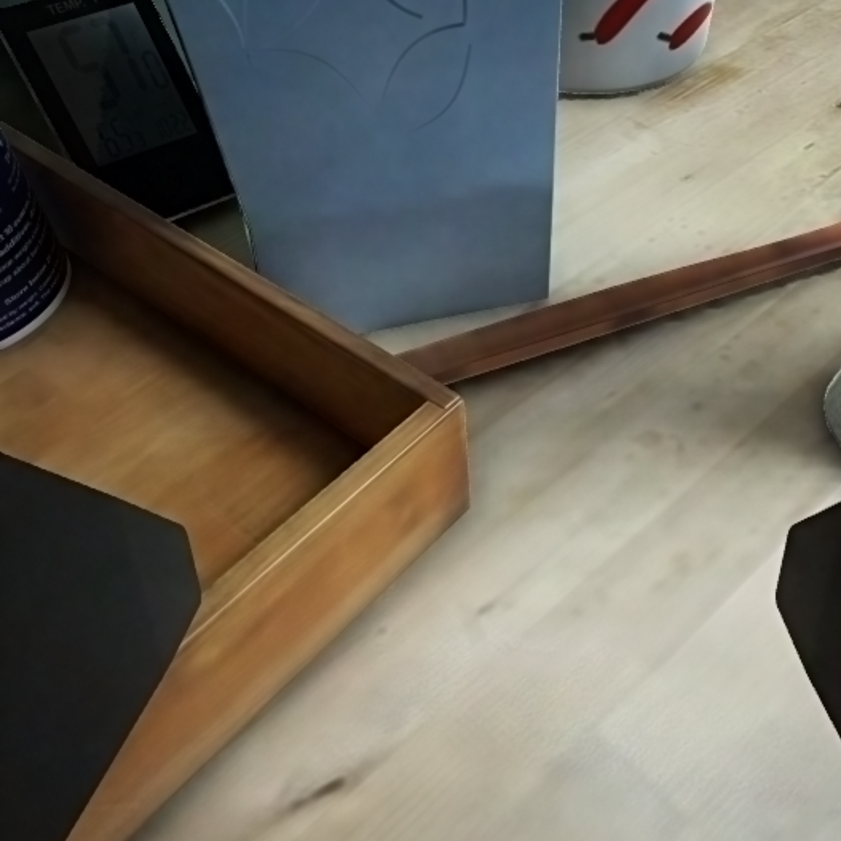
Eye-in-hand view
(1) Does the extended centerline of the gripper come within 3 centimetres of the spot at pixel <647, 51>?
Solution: No.
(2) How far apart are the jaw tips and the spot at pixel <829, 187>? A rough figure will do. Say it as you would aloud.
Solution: Thirty-five centimetres.
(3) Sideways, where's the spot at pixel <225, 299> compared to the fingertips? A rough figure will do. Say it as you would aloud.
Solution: Nine centimetres left.
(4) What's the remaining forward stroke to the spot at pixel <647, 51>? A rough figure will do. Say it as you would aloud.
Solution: Thirty-eight centimetres.
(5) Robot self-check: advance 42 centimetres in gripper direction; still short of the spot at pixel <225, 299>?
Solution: No.
